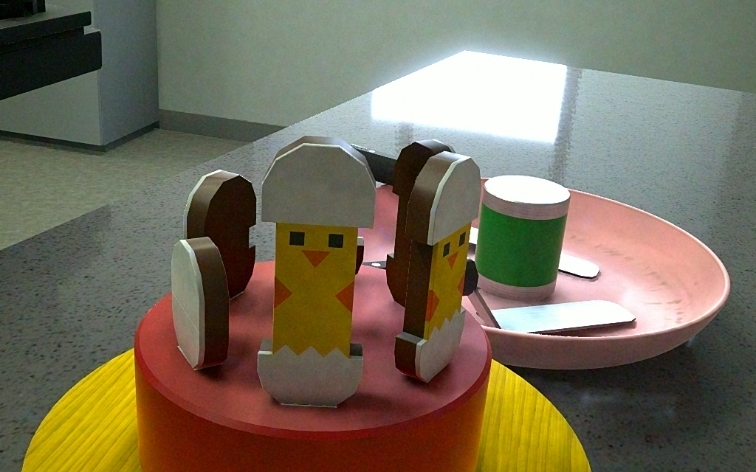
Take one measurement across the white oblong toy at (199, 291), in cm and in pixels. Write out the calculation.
Physical span: about 3.4 cm
Edge pixels: (198, 238), (202, 367)
Apparent span = sqrt((202 - 198)^2 + (367 - 238)^2) = 129 px
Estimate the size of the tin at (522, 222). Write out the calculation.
Physical span: about 7.2 cm
Edge pixels: (511, 300), (529, 177)
Apparent span = sqrt((529 - 511)^2 + (300 - 177)^2) = 124 px
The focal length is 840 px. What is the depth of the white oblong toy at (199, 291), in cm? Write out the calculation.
Depth = focal length * physical span / apparent span = 840 * 3.4 / 129 = 22.1 cm
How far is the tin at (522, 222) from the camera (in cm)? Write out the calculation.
Depth = focal length * physical span / apparent span = 840 * 7.2 / 124 = 48.8 cm
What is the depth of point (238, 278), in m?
0.263
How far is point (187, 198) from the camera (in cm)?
60.1
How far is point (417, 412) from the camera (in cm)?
21.3
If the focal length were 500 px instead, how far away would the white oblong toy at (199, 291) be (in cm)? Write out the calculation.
Depth = focal length * physical span / apparent span = 500 * 3.4 / 129 = 13.2 cm
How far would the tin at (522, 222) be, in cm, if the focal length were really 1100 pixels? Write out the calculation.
Depth = focal length * physical span / apparent span = 1100 * 7.2 / 124 = 63.9 cm
